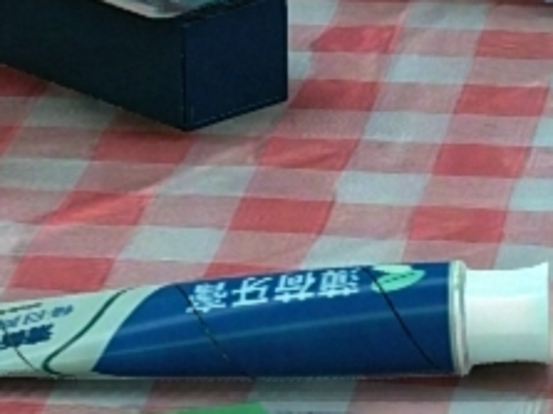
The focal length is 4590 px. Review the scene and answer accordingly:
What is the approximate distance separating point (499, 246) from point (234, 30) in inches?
6.26

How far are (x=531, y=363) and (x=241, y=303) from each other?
0.093 meters

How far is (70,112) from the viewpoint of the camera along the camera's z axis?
1642 millimetres

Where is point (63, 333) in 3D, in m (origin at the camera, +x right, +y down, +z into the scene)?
(-0.066, 0.039, 1.409)

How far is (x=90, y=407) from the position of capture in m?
1.393

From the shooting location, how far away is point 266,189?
1567mm

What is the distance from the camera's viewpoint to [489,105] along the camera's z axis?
1644 millimetres

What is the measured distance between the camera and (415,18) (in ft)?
5.694

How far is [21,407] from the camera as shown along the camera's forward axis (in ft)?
4.574

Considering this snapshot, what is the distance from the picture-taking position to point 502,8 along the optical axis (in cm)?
174.5

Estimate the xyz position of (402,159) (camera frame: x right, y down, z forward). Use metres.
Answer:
(0.044, -0.016, 1.592)

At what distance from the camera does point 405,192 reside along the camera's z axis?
156.3 centimetres

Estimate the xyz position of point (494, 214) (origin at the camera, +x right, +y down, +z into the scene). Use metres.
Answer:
(0.073, 0.003, 1.542)

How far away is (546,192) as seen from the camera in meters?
1.561
